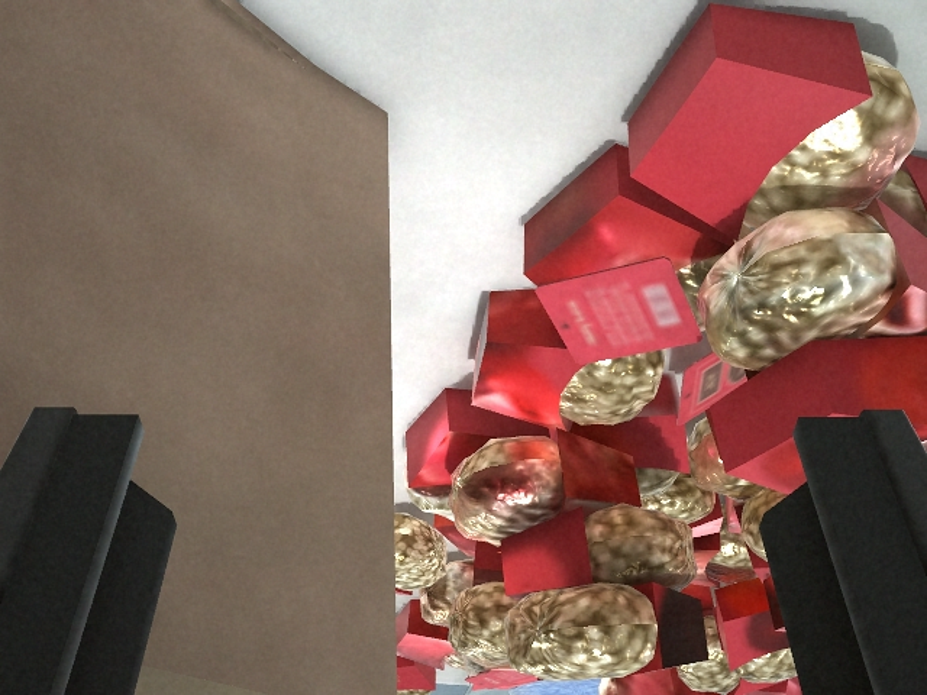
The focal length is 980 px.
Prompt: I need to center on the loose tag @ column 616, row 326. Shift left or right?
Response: right

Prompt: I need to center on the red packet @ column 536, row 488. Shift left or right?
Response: right

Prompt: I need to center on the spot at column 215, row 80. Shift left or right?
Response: left

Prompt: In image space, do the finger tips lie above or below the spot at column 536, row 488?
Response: above

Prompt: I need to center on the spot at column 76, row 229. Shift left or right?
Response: left

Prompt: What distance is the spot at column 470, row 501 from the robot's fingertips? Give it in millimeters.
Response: 354

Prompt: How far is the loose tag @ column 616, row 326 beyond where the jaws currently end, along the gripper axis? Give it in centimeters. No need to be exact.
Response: 21

